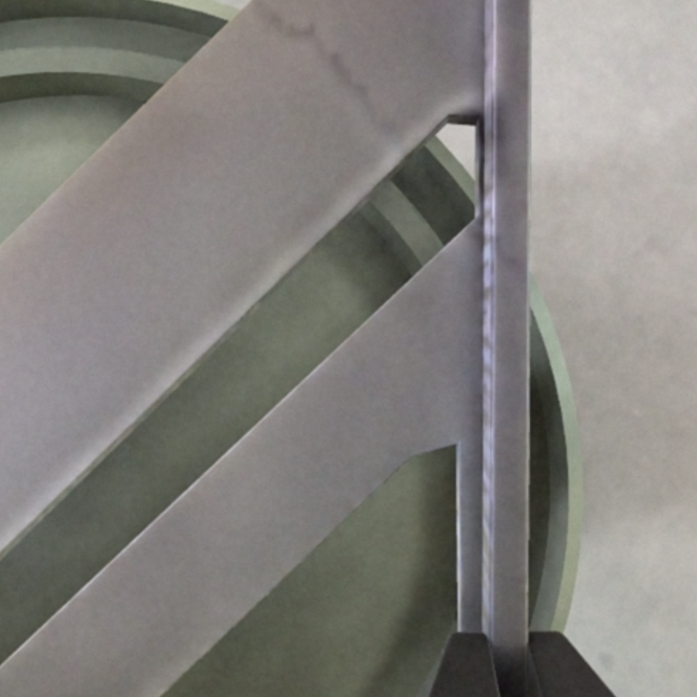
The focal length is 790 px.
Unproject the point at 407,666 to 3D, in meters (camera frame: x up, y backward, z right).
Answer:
(-0.054, -0.133, 0.010)

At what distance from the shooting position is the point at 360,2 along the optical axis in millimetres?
90

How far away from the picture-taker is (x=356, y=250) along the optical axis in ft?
0.429

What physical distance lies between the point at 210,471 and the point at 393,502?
0.045 metres

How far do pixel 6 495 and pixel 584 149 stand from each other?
31.3cm

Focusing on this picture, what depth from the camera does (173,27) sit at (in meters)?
0.129

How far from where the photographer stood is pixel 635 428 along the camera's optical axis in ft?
1.165

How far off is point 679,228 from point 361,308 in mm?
270

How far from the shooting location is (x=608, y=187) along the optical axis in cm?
35.1

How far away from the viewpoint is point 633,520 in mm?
357

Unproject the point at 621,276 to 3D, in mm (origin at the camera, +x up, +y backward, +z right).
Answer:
(33, -352, 124)

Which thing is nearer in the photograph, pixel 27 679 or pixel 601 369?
pixel 27 679

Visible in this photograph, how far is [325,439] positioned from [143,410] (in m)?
0.022

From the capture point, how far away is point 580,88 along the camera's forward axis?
1.147 feet

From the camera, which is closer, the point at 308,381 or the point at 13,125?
the point at 308,381

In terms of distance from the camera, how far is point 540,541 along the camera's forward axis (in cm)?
12.9

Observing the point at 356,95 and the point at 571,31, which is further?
the point at 571,31
